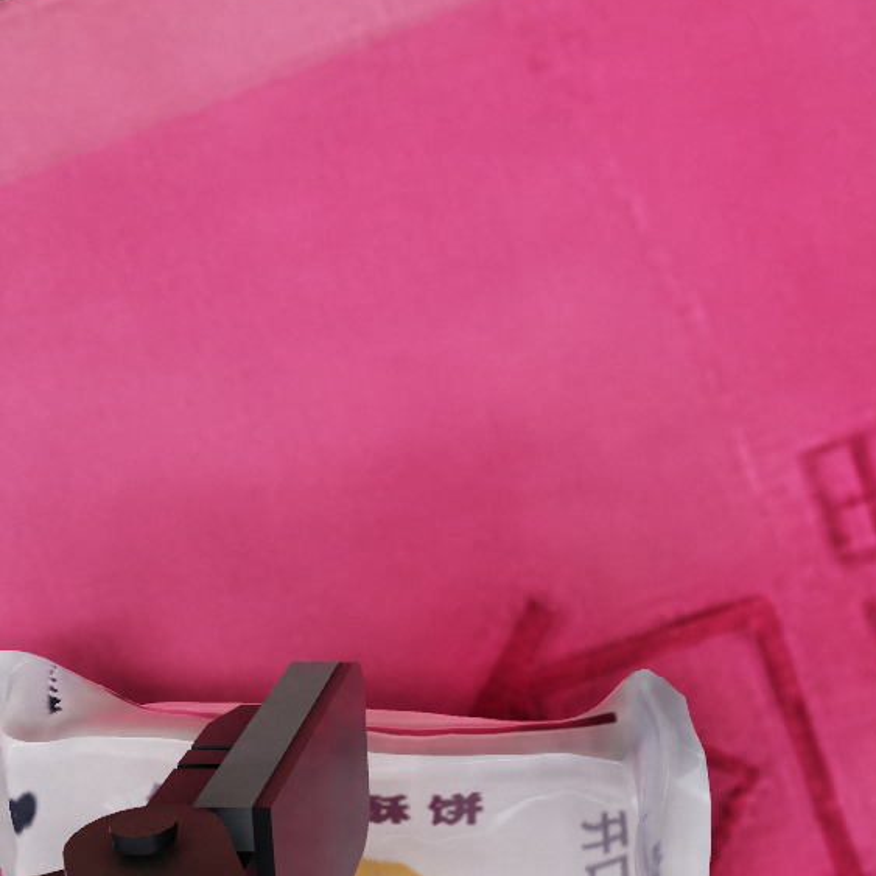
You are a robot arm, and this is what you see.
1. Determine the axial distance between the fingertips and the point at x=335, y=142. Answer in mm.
67mm
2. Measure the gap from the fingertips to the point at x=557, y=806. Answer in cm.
4.0cm
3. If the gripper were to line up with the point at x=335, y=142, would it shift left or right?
left
